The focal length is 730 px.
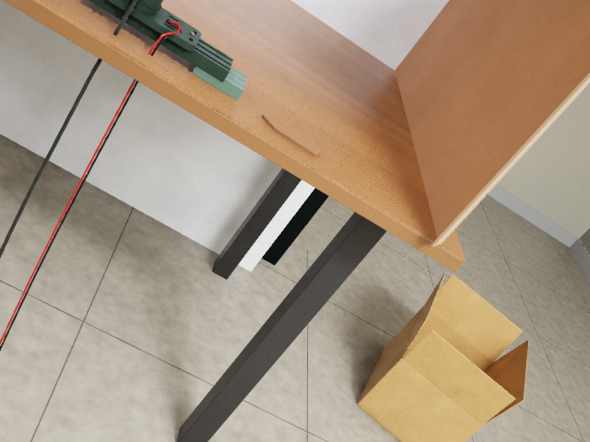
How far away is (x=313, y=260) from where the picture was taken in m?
2.463

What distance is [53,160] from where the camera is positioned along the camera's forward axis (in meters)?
2.002

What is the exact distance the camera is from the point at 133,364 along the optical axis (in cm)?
160.2

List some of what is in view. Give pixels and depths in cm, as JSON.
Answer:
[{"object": "cardboard scrap", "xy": [278, 127], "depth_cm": 105.7}]

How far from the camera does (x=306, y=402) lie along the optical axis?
6.081ft

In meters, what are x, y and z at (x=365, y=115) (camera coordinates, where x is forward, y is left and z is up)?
(1.387, -0.135, 0.202)

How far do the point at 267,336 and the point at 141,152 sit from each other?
33.05 inches

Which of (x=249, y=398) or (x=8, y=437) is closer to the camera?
(x=8, y=437)

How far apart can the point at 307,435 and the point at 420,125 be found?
80.6cm

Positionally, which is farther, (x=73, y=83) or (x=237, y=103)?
(x=73, y=83)

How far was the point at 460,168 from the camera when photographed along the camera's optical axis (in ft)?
3.849

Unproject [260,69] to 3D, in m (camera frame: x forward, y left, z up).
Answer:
(1.229, 0.059, 0.257)

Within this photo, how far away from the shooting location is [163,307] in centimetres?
181.2

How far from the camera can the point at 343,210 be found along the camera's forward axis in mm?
2933

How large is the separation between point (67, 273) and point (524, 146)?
3.713ft

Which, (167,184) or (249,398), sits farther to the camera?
(167,184)

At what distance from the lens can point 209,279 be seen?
201.9cm

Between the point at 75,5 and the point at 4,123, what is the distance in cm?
109.1
